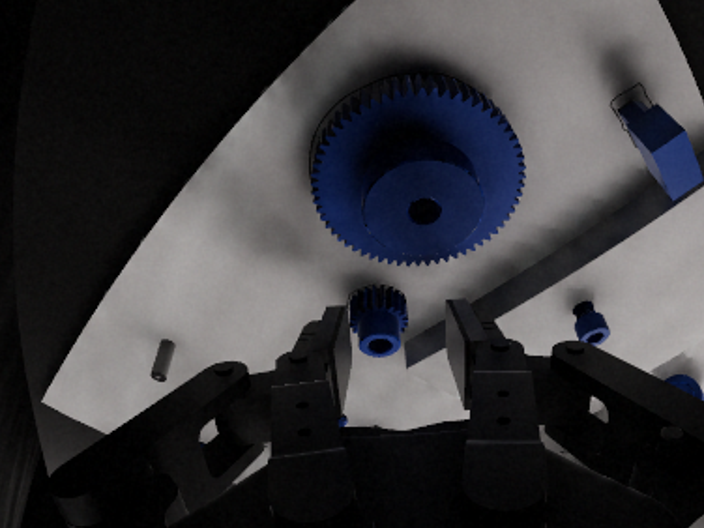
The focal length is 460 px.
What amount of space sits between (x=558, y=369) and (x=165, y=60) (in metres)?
0.135

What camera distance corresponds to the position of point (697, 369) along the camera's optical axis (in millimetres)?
231

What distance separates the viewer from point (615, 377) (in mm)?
88

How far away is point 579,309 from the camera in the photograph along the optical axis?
160 millimetres

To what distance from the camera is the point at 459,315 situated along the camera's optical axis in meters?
0.136

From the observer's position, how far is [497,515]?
51 millimetres

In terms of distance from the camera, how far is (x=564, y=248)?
0.157 meters

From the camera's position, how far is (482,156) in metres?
0.121

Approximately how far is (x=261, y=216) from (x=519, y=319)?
101mm

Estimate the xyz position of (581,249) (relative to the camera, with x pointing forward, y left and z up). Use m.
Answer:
(0.150, -0.081, 0.004)

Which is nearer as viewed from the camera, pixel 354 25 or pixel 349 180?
pixel 354 25

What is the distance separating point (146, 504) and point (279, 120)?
102 mm

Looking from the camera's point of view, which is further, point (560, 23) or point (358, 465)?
point (560, 23)

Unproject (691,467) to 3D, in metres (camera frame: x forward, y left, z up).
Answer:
(0.063, -0.061, -0.039)

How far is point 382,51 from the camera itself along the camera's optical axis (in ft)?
0.364

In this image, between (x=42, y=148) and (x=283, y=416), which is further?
(x=42, y=148)

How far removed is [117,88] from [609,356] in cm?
15.7
